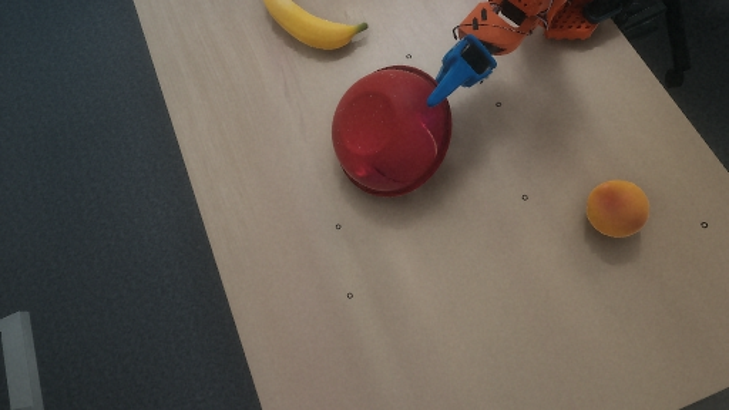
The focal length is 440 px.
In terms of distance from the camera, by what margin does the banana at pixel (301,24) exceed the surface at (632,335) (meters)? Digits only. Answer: 0.131
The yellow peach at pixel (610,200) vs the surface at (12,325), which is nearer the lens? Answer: yellow peach at pixel (610,200)
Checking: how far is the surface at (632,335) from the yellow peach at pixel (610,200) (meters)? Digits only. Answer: 0.153
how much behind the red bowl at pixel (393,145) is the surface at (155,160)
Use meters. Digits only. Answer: 1.003
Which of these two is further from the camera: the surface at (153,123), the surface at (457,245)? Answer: surface at (153,123)
